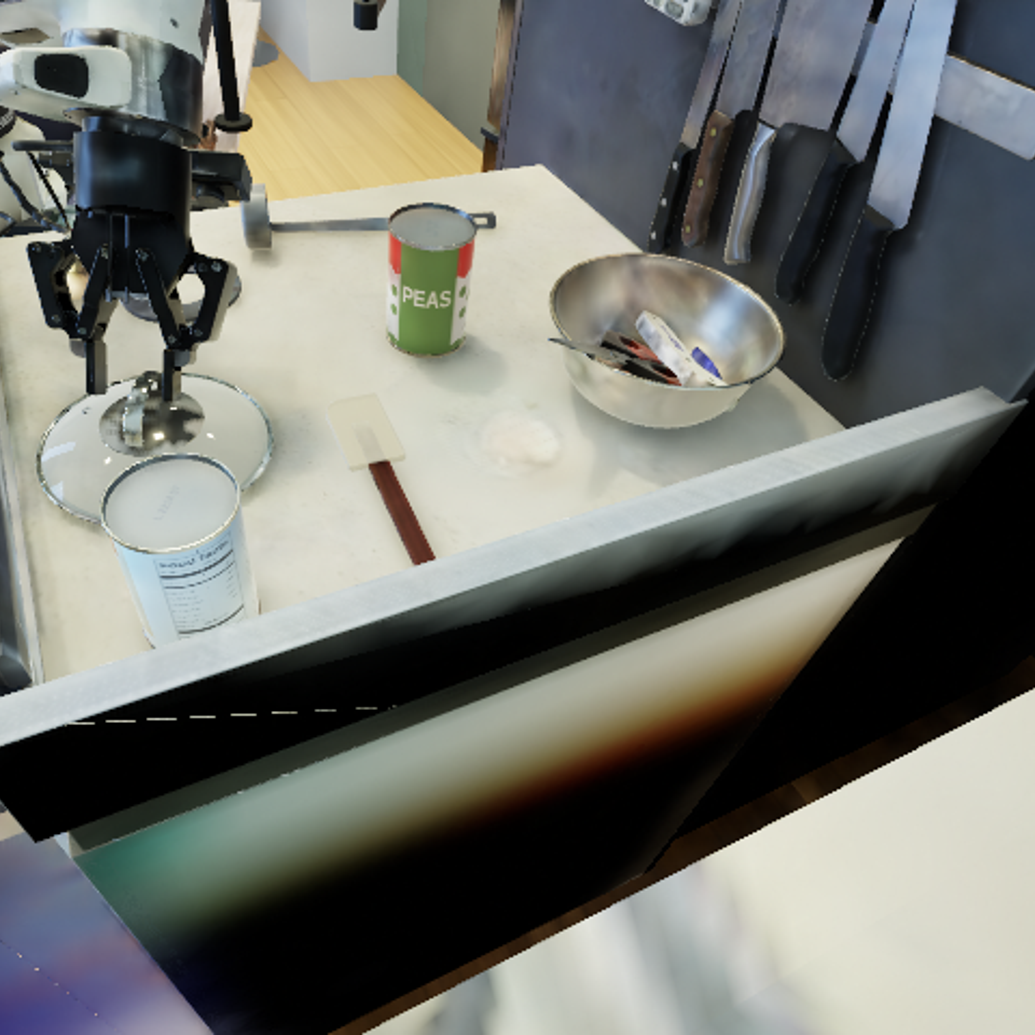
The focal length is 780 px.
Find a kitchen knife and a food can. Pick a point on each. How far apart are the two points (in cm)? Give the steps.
Kitchen knife: pixel (826, 188), depth ≈ 62.2 cm
Food can: pixel (436, 242), depth ≈ 64.6 cm
Gap across the image ≈ 31.4 cm
Depth gap = 64.6 - 62.2 = 2.4 cm
Distance = sqrt(gap across the image^2 + depth gap^2) = sqrt(31.4^2 + 2.4^2) = 31.5 cm
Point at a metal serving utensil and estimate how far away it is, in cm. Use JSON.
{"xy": [253, 216], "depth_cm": 77.6}
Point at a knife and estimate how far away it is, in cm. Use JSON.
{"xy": [930, 14], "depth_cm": 52.3}
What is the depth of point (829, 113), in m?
0.607
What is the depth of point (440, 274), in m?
0.654
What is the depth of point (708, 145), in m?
0.719
